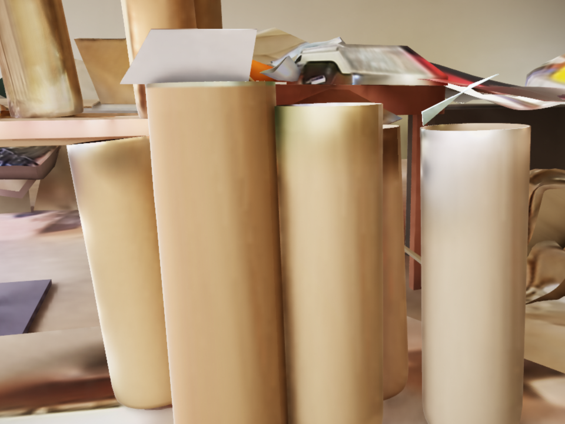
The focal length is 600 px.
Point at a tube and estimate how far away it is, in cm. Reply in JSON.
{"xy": [468, 325], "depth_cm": 63.1}
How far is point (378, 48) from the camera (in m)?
2.025
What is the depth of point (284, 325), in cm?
61.7
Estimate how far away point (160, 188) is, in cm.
55.4
